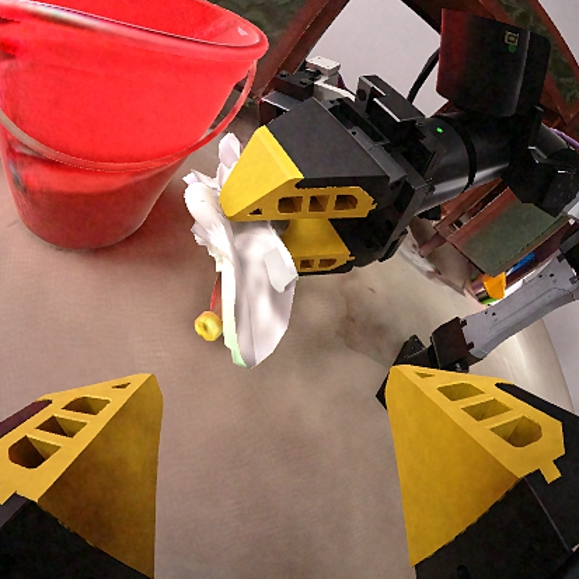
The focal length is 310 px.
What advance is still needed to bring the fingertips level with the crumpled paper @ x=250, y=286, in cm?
4.7 centimeters from the fingertips.

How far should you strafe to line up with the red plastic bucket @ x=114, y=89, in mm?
Approximately 111 millimeters to the left.

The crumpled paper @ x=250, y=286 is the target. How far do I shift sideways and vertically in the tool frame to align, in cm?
Move 0.9 centimeters to the left and 1.0 centimeters up.

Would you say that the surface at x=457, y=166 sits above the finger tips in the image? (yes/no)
Yes.

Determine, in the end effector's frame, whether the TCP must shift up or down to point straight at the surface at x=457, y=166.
In the tool frame, pointing straight at the surface at x=457, y=166 requires the gripper to move up.

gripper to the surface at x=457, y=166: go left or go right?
I'd say right.

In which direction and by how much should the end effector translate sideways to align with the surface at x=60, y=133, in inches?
Estimate: 6.5 inches to the left.

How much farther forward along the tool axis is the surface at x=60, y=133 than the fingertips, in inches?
5.9 inches in the pointing direction.

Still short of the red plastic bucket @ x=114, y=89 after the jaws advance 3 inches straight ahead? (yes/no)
Yes

